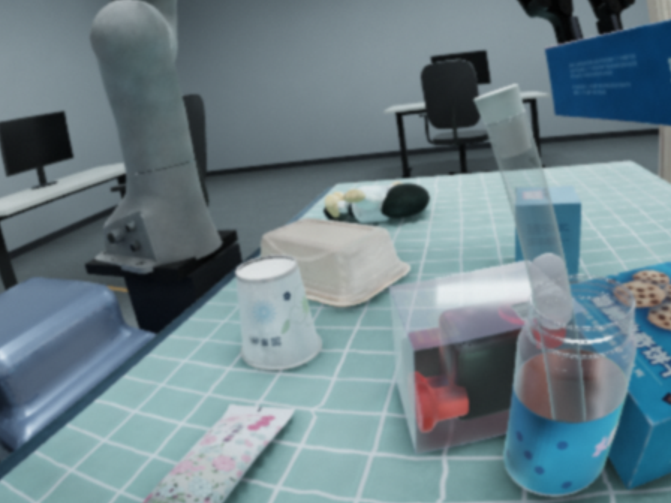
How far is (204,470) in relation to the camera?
23.1cm

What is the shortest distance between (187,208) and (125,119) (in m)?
0.160

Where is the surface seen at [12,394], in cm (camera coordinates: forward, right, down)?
(36.4, -32.6, 16.3)

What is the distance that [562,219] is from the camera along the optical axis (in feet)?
1.343

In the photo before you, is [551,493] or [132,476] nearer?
[551,493]

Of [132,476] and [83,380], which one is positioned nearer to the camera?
[132,476]

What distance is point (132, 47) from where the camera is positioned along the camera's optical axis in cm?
46.8

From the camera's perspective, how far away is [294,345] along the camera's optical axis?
369 mm

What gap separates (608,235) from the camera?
1.686ft

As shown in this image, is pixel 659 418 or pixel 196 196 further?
pixel 196 196

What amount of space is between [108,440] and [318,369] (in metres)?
0.179

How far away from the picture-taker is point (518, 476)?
21.5 cm

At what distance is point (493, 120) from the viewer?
6.68 inches

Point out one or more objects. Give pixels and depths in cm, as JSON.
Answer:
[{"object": "round container", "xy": [584, 366], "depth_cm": 17.5}, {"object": "white paper cup", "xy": [271, 298], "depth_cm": 35.4}, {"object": "beige food container", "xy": [327, 259], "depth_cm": 47.3}]

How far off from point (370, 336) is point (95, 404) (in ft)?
0.827

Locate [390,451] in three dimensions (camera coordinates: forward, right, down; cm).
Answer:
(26.9, 3.7, 12.9)

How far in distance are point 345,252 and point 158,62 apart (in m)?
0.350

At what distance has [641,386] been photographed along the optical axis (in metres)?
0.201
